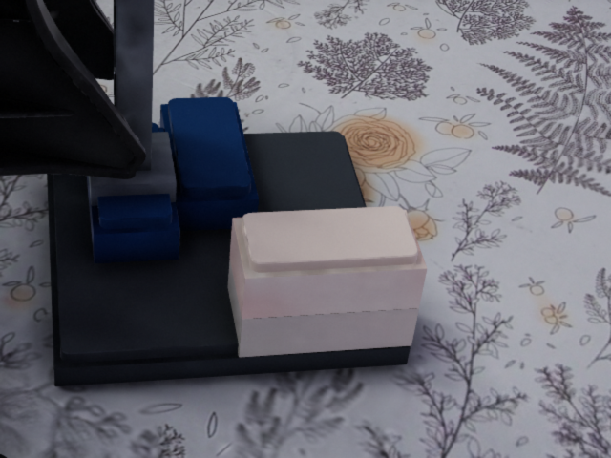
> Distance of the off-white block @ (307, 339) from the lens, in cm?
47
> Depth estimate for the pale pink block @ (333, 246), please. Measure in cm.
45
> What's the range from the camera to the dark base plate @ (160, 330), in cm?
47
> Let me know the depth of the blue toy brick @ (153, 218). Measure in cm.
48
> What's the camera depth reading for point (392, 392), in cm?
48
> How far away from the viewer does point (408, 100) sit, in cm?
62
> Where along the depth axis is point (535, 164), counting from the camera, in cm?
59
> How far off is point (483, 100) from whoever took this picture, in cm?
62
